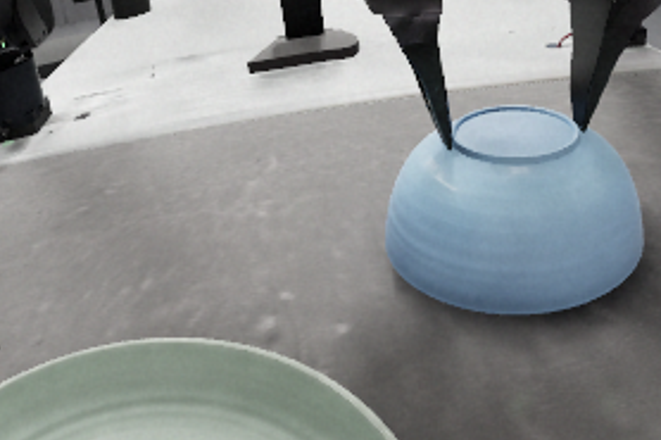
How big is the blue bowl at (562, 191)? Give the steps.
Actual size ≈ 11.9 cm
Opposite edges: (388, 209), (639, 209)
Size in pixels = 639 - 388 = 251 px
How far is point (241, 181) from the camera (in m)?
0.40
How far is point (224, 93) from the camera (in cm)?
54.9
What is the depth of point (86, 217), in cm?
37.2
